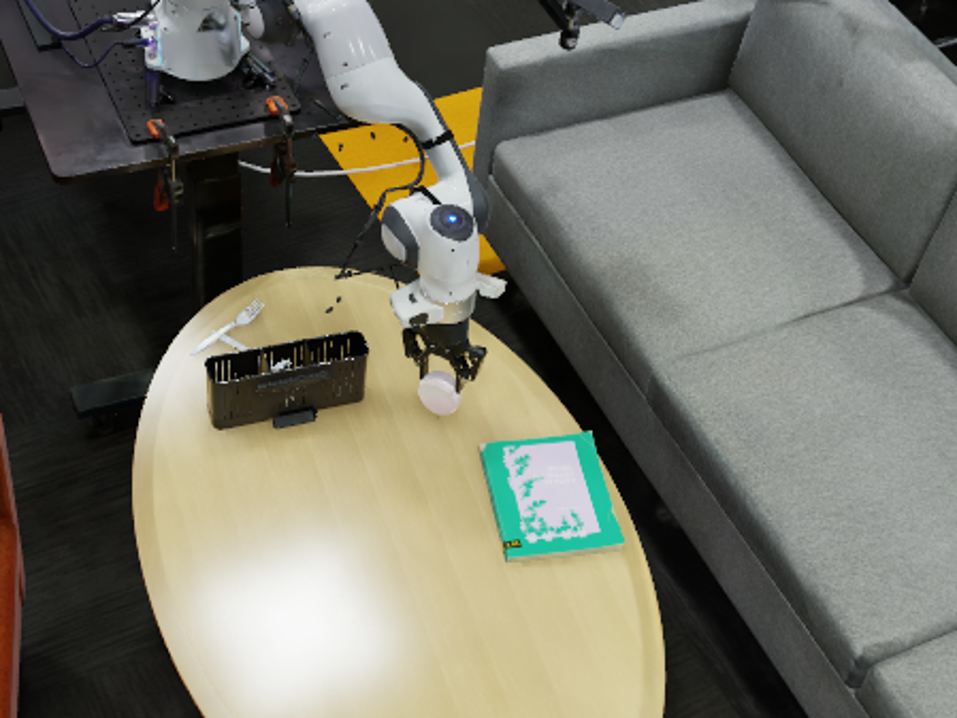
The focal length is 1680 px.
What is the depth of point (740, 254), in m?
3.34
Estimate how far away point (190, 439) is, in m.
2.70
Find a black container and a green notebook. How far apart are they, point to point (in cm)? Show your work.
Black container: at (267, 388), depth ≈ 267.8 cm
Green notebook: at (559, 508), depth ≈ 267.7 cm
Offset in the image plane ≈ 50.2 cm
Depth offset = 267.8 − 267.7 = 0.1 cm
Total distance = √(offset in the image plane² + depth offset²) = √(50.2² + 0.1²) = 50.2 cm
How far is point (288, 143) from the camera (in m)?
2.94
